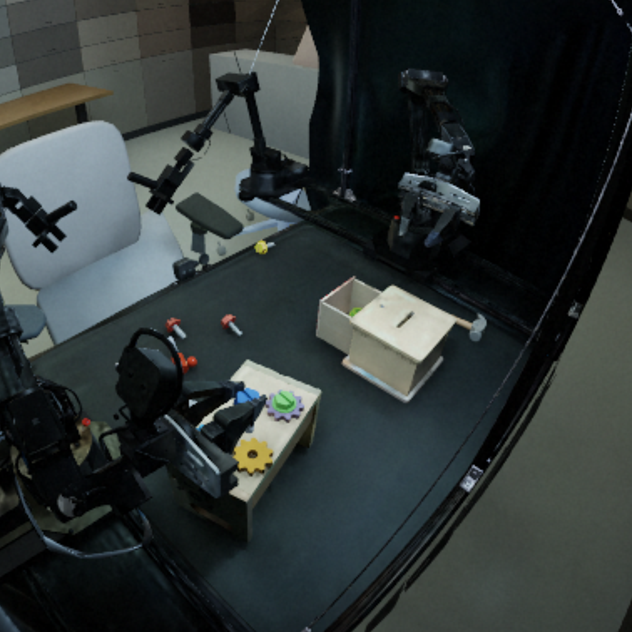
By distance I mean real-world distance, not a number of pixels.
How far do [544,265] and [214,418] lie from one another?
3.183 feet

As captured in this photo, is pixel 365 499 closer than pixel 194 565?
No

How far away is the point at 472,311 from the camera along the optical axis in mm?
1073

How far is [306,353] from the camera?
923mm

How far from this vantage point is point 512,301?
112.0 centimetres

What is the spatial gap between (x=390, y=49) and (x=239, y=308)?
2.499ft

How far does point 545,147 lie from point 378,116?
0.462 metres

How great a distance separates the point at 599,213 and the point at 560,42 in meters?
0.656

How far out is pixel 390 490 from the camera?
0.704m

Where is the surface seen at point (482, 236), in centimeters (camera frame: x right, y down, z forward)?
(44.6, -20.8, 121.4)

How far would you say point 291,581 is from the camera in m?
0.578

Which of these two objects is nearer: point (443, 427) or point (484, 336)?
point (443, 427)

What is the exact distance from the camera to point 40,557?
0.521 metres

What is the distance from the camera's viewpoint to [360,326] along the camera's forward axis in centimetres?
82.9

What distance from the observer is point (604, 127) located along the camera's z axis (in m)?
0.852

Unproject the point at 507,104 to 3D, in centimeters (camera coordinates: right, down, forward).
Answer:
(47.9, -50.1, 102.5)

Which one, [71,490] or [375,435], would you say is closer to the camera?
[71,490]
